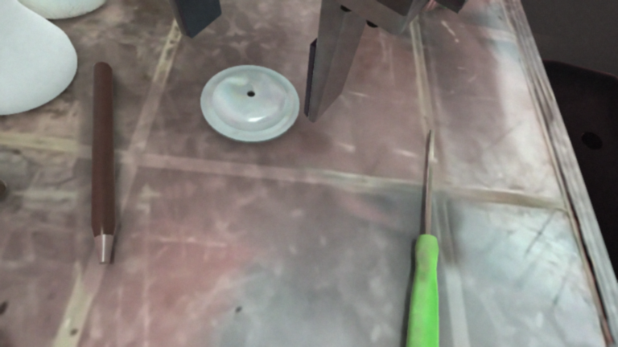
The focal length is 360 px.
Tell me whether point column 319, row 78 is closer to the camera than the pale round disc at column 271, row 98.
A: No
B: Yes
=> B
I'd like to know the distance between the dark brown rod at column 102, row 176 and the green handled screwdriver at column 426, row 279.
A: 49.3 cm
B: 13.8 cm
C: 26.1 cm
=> B
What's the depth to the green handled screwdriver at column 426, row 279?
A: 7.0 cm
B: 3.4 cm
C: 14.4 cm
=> C
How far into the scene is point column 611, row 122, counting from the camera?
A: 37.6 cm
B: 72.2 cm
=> B
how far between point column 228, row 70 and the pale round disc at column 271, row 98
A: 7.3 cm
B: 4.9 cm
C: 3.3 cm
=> C
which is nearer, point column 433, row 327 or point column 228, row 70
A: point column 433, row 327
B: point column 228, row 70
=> A
